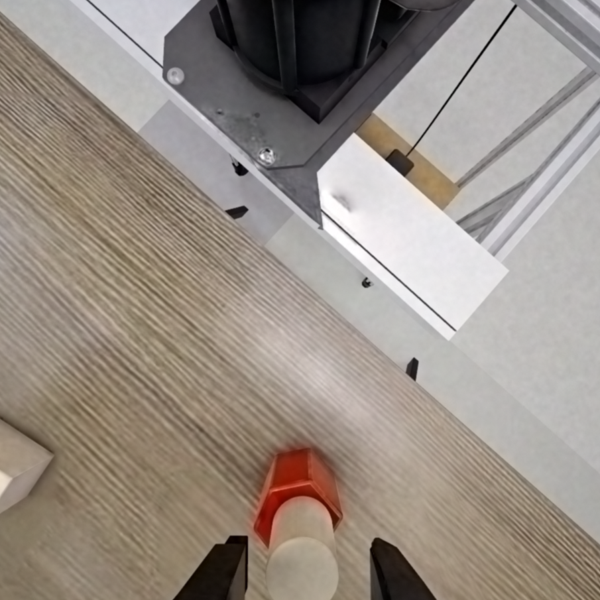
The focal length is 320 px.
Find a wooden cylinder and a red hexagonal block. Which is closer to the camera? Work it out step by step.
Wooden cylinder: at (300, 588), depth ≈ 12.4 cm
Red hexagonal block: at (301, 463), depth ≈ 17.4 cm
Compare the depths: 12.4 < 17.4
Closer: wooden cylinder
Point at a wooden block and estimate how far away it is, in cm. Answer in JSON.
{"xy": [6, 461], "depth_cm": 17.2}
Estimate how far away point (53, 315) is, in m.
0.197
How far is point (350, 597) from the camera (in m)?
0.192
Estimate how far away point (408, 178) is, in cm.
76.6
